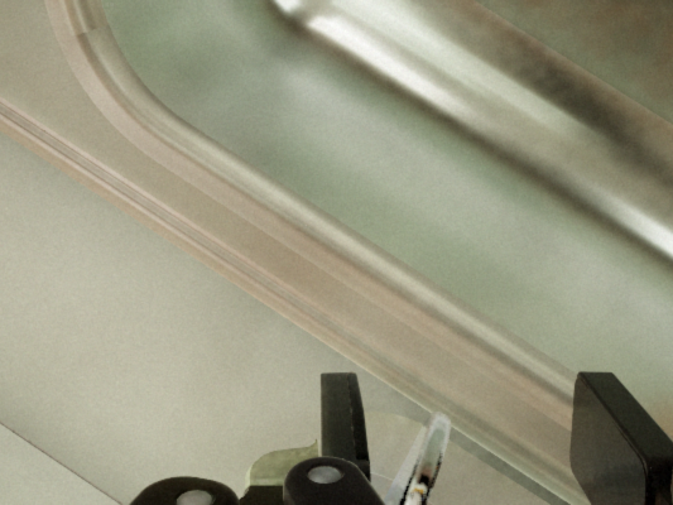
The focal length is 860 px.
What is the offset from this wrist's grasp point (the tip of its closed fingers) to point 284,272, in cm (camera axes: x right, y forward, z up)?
(-4.0, 8.1, 2.6)

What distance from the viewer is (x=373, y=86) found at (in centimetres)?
31.1

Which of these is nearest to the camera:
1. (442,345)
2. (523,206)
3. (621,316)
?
(442,345)

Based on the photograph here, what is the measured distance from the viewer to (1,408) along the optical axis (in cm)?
32.8

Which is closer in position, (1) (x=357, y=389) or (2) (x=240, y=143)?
(1) (x=357, y=389)

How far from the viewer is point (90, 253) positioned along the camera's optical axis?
27.5 centimetres

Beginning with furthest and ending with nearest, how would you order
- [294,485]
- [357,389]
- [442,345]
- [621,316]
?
[621,316]
[442,345]
[357,389]
[294,485]

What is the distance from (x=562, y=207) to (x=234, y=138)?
0.124 metres

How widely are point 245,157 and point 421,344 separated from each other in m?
0.075

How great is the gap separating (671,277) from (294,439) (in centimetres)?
14.5

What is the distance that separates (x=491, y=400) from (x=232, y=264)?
0.085 metres

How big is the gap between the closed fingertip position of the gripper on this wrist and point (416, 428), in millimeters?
91

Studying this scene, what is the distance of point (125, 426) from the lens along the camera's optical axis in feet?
1.012

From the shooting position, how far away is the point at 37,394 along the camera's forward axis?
1.040 ft

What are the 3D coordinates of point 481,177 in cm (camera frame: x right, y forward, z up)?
(5.1, 30.3, 2.7)

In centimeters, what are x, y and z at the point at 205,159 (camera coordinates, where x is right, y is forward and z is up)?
(-3.7, 24.4, 2.6)

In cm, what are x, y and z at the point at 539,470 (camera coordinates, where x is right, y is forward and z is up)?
(5.9, 25.1, -6.4)

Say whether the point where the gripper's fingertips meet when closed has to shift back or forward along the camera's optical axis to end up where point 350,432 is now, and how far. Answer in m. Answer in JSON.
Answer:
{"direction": "back", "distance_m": 0.031}

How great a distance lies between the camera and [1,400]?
326 millimetres

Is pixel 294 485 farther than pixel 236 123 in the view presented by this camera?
No

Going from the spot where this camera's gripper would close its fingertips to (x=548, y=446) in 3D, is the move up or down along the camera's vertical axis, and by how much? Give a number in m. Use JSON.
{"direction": "down", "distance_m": 0.024}

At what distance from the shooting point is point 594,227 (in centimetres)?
30.7

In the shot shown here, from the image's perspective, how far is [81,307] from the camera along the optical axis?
288 millimetres

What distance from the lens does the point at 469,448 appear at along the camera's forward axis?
0.853 feet

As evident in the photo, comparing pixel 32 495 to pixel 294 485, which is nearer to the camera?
pixel 294 485

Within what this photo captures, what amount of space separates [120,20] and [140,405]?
0.433ft

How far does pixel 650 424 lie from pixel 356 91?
19.1cm
